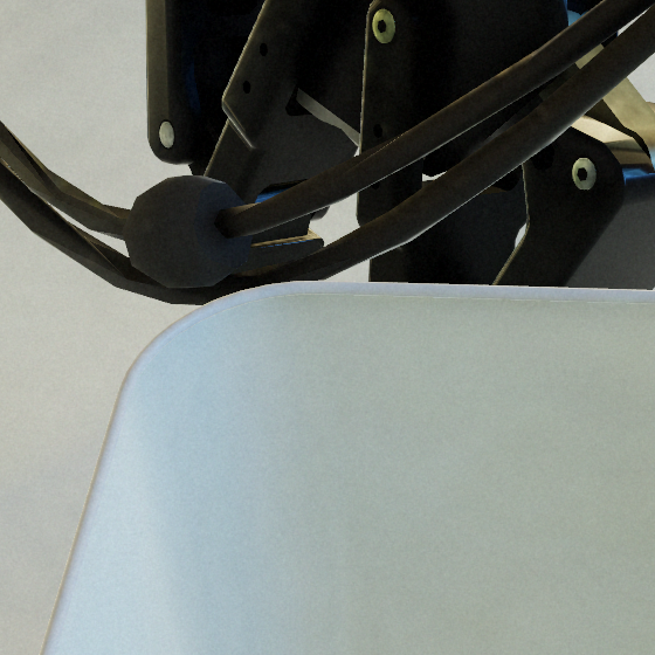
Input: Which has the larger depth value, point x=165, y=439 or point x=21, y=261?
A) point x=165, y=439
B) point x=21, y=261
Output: B
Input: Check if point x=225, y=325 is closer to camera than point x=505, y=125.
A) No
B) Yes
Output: B
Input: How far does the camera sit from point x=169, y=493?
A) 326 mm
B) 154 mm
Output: A
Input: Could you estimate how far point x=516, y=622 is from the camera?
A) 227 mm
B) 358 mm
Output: B
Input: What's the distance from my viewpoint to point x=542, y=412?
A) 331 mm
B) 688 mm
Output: A
